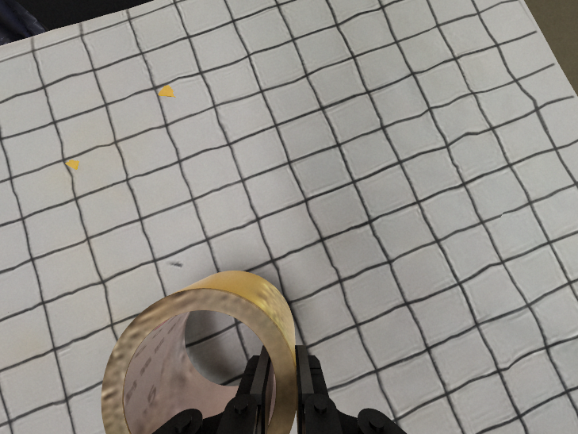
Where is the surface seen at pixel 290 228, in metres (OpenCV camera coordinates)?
(0.001, 0.011, 0.158)

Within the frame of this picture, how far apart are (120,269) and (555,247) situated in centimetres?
38.6

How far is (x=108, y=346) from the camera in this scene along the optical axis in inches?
5.69

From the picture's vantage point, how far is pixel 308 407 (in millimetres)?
65

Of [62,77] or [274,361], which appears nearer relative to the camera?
[274,361]

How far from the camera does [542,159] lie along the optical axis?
16.7cm

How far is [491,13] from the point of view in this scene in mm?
185

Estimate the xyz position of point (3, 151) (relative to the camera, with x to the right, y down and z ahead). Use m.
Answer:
(-0.258, -0.059, 0.162)

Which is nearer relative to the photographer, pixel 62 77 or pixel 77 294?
pixel 77 294

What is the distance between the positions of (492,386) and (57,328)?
0.362 metres

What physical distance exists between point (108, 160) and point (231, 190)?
11.7 cm

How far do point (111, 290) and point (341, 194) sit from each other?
0.216 meters

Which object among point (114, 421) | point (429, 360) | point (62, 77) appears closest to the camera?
point (114, 421)

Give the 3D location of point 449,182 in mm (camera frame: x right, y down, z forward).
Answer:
(149, -33, 165)

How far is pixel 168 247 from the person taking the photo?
154mm

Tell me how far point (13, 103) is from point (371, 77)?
1.110 feet

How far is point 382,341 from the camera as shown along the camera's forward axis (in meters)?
0.147

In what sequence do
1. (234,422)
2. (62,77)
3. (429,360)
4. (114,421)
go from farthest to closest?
(62,77) → (429,360) → (114,421) → (234,422)

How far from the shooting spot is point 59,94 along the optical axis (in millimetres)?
169

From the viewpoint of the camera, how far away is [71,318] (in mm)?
146

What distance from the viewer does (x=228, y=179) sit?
0.528ft

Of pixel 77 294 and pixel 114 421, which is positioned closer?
pixel 114 421

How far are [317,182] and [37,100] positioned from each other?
0.895 ft
